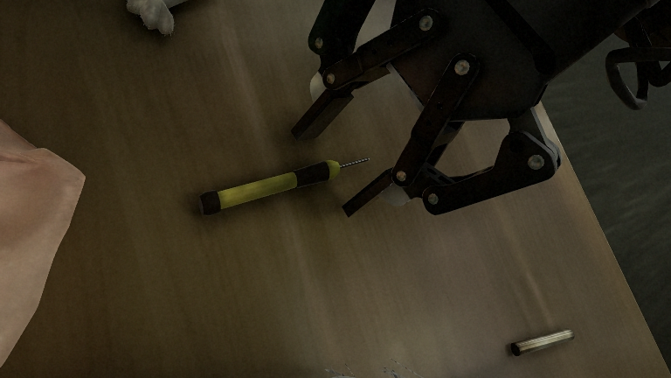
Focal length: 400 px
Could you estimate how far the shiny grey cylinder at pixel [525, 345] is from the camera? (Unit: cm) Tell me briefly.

26.8 centimeters, roughly.

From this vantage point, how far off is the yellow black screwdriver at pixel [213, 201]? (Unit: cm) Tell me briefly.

Maybe 19.6 centimeters.

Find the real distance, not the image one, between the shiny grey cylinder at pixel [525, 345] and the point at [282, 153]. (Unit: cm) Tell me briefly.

Around 20.5 centimeters, point to point.

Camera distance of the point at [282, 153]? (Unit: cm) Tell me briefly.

Around 23.6 centimeters.

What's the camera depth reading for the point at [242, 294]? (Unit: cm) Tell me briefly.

That's 20.0 centimeters.

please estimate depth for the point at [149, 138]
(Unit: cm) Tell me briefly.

Depth: 20.4 centimeters.

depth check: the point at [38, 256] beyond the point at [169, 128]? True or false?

false

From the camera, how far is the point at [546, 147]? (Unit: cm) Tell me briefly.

Somewhere near 16.3 centimeters.

